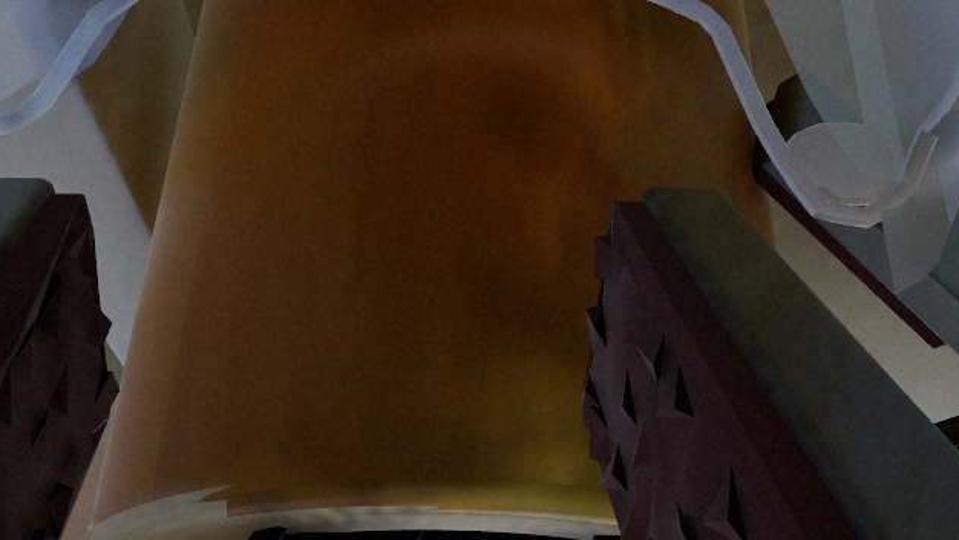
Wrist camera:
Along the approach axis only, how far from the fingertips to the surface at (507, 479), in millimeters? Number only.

18

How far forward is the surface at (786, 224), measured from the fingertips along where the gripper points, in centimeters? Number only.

17.7

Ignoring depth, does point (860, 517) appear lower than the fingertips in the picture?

Yes.

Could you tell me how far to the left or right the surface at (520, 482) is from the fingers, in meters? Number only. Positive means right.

0.016

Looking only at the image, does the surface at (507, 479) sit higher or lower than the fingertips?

Lower.

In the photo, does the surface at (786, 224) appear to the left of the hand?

No.

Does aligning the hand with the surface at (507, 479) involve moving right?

Yes.

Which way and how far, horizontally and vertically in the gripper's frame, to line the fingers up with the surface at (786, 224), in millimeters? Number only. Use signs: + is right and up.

[104, -68]

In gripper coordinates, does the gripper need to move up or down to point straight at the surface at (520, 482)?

down

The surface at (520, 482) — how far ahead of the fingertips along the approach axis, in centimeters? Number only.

1.8

